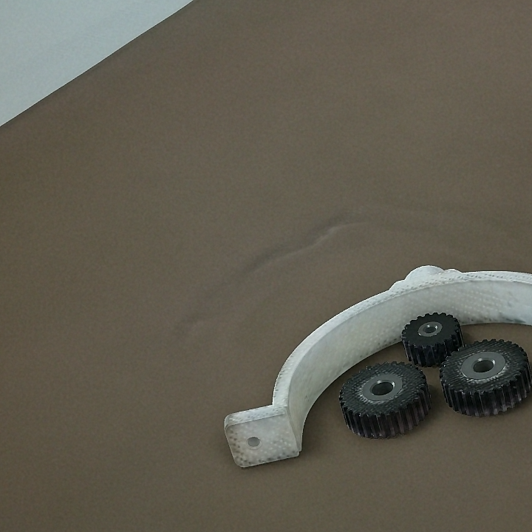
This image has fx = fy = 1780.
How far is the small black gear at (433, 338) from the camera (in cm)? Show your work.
True size ~ 2.2 cm
Edges: (403, 347), (461, 332)
Size in pixels = sqrt((461 - 403)**2 + (347 - 332)**2) = 60 px
Distance = focal length * true size / size in pixels = 1780 * 2.2 / 60 = 65.3 cm
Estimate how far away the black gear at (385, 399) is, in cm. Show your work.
True size ~ 3.2 cm
Edges: (342, 411), (428, 388)
Size in pixels = sqrt((428 - 342)**2 + (411 - 388)**2) = 89 px
Distance = focal length * true size / size in pixels = 1780 * 3.2 / 89 = 64.0 cm
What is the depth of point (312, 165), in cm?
80.8
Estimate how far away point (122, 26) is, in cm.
98.7
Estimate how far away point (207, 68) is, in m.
0.915
